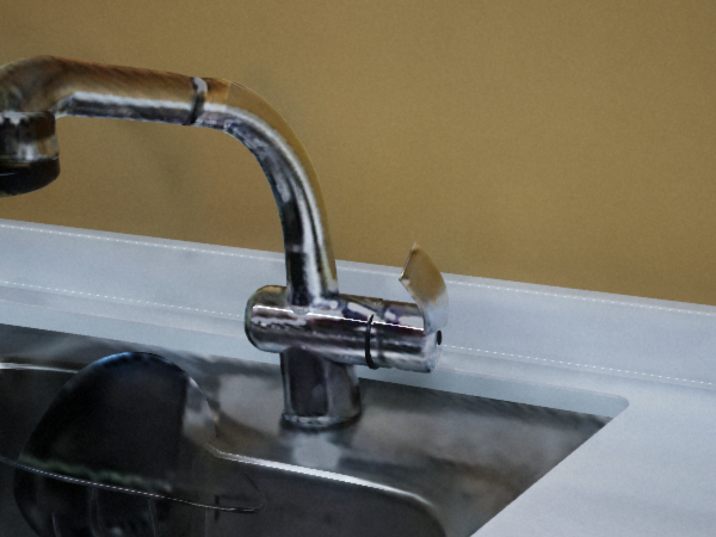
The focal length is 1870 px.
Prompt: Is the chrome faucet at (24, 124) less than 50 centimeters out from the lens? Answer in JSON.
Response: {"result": false}

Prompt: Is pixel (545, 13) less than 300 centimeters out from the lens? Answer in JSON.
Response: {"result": true}

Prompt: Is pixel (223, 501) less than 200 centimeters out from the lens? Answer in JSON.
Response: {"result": true}

